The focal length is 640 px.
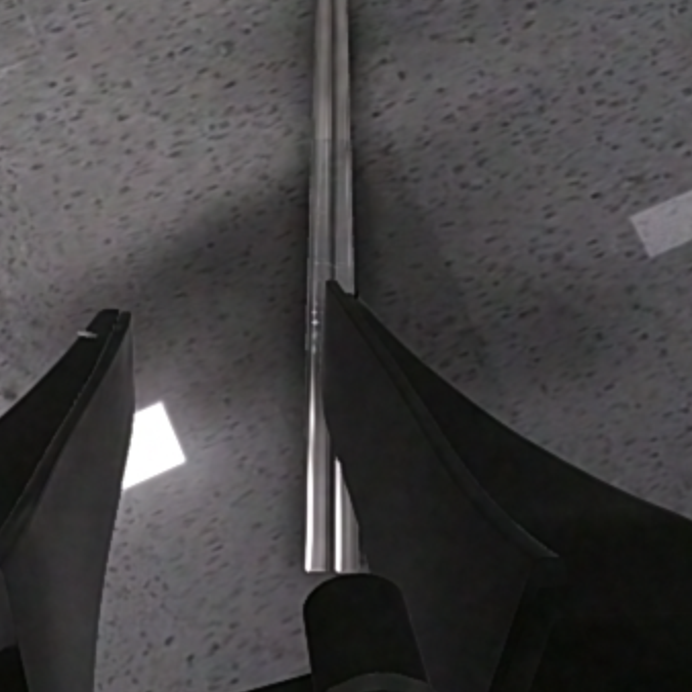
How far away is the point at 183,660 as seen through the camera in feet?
0.61

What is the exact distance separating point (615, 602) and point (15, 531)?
0.151 ft

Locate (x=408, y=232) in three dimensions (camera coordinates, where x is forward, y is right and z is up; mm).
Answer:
(185, 16, 34)

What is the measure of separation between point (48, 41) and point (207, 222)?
0.232ft

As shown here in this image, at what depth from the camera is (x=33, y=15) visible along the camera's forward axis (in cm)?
15.4

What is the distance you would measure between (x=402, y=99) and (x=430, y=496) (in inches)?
5.23

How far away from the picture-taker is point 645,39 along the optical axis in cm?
19.3

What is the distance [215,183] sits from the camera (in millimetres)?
172

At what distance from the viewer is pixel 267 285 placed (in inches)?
7.02

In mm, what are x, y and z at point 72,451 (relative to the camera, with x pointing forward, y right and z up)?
(74, -32, -12)

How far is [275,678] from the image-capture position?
0.628 feet

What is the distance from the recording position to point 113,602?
0.18 meters

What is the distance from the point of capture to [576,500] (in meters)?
0.07

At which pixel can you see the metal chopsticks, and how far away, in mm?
[332,209], 174 mm
